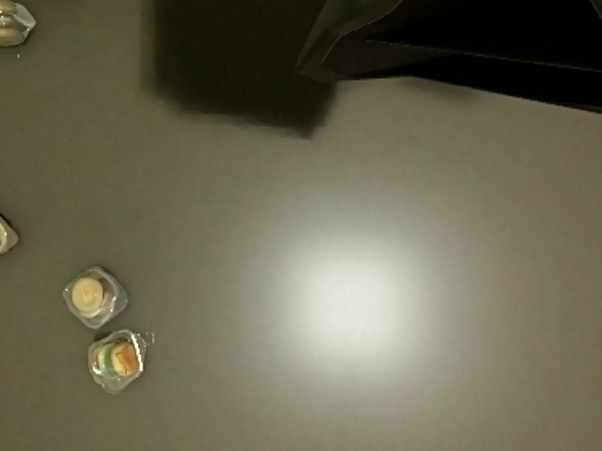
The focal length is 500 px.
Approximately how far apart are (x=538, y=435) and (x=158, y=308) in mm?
284

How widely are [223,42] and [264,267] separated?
16.9 centimetres

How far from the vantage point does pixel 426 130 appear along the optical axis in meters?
0.376

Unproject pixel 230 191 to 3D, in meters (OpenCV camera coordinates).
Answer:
(-0.054, -0.025, 0.367)

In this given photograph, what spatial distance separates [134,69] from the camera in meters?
0.367

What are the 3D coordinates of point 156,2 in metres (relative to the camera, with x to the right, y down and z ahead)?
(-0.110, -0.167, 0.370)

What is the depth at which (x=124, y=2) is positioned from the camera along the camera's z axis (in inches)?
14.52

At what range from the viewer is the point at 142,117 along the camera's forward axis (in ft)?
1.201

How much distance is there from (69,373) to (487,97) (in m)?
0.366

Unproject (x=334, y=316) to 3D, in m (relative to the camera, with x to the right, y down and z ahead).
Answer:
(0.023, 0.067, 0.367)

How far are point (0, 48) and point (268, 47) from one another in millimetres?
208

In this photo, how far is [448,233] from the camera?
1.225ft

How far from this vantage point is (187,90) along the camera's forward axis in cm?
36.8

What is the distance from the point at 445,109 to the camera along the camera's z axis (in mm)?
377

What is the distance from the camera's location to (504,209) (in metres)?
0.376

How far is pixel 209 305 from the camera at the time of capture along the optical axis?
363 mm

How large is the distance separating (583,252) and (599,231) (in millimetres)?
17

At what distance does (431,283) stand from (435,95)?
133 mm
